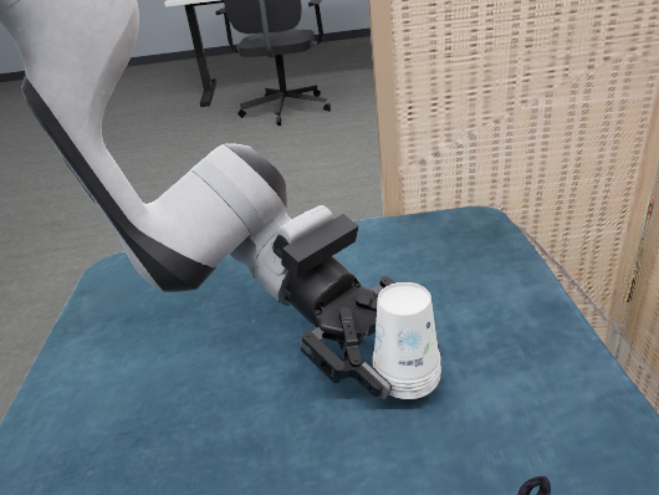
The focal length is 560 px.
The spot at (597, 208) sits 1003 mm from the camera.
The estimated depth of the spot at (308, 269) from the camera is 597 mm.
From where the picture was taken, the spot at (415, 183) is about 968 mm away.
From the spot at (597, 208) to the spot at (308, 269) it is 660 mm.
